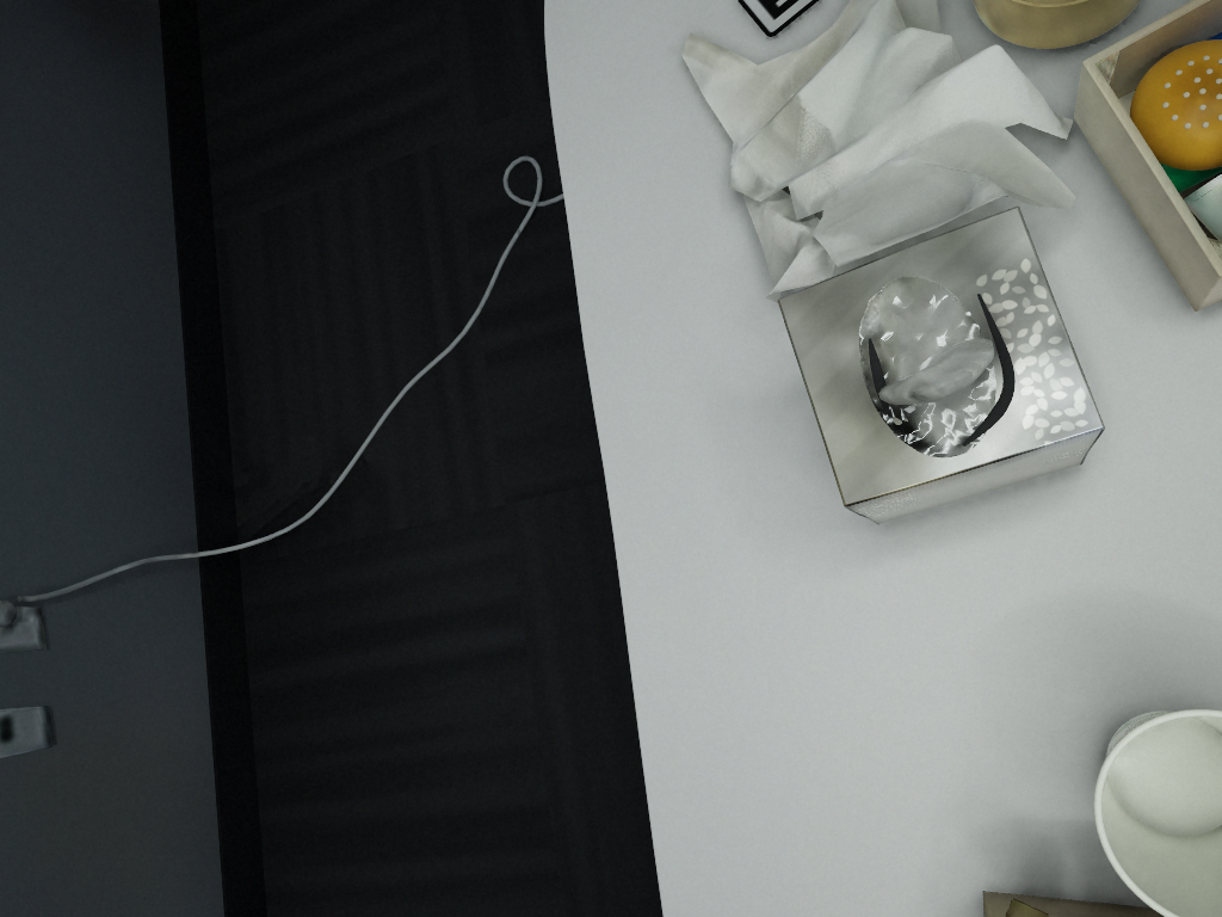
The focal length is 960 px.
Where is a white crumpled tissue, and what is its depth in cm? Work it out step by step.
Position in the image: (887, 98)
Edges: (730, 168), (1025, 75)
Size in the image = √((1025 − 730)² + (168 − 75)²) = 309 px
Physical size ≈ 17.1 cm
Distance = focal length × physical size ÷ size in the image = 960 × 17.1 ÷ 309 = 53.1 cm
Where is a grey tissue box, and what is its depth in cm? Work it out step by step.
Position in the image: (954, 405)
Edges: (816, 421), (1066, 328)
Size in the image = √((1066 − 816)² + (421 − 328)²) = 267 px
Physical size ≈ 11.3 cm
Distance = focal length × physical size ÷ size in the image = 960 × 11.3 ÷ 267 = 40.6 cm
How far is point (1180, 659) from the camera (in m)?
0.49
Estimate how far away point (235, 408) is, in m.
1.66
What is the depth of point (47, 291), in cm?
138.0
